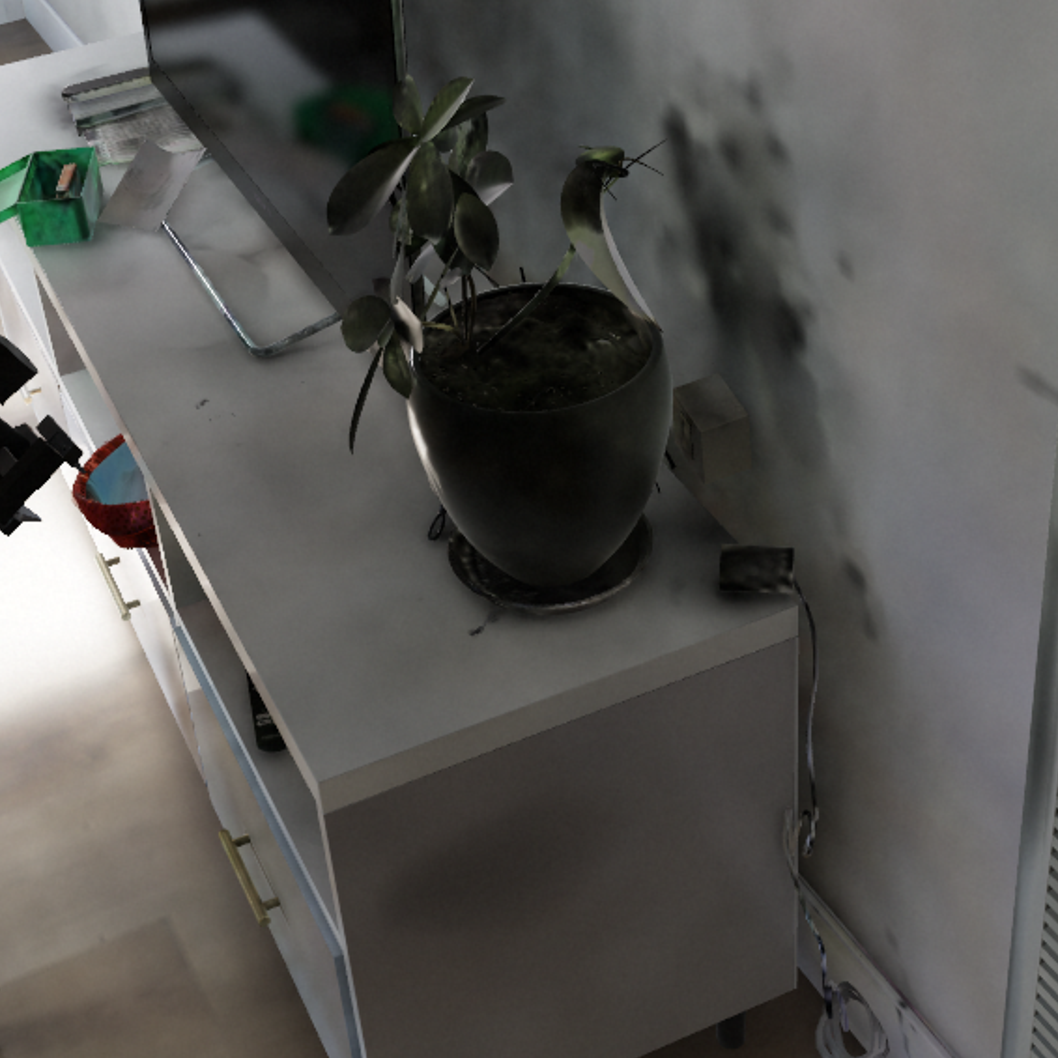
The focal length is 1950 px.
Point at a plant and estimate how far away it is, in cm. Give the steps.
Position in the image: (488, 372)
Opposite edges: (344, 340), (654, 318)
Size in pixels = √((654 - 344)² + (340 - 318)²) = 311 px
True size ≈ 26.5 cm
Distance = focal length · true size / size in pixels = 1950 · 26.5 / 311 = 166.2 cm
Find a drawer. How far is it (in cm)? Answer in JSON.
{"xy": [262, 855], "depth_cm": 196.6}
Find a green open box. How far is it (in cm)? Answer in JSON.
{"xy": [51, 214], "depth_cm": 238.3}
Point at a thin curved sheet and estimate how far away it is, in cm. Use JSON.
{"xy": [156, 165], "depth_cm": 251.9}
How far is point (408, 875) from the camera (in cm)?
167.7
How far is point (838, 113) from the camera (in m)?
1.55
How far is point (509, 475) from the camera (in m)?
1.61
